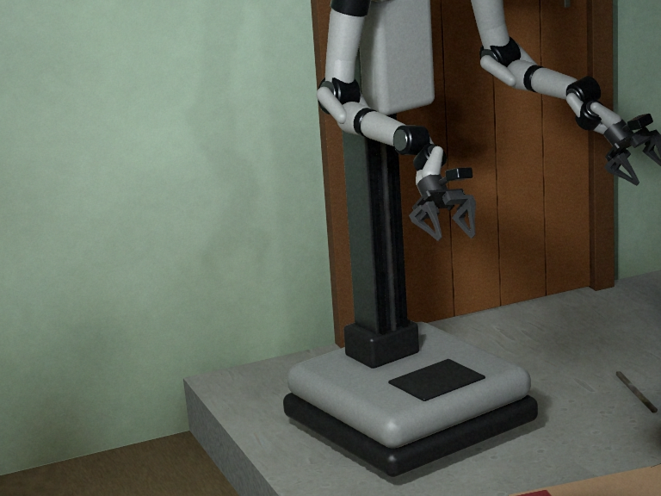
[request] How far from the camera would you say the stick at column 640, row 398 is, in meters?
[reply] 4.35 m.
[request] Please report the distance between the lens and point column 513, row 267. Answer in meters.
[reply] 4.99 m.
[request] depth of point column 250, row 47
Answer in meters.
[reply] 4.47 m.
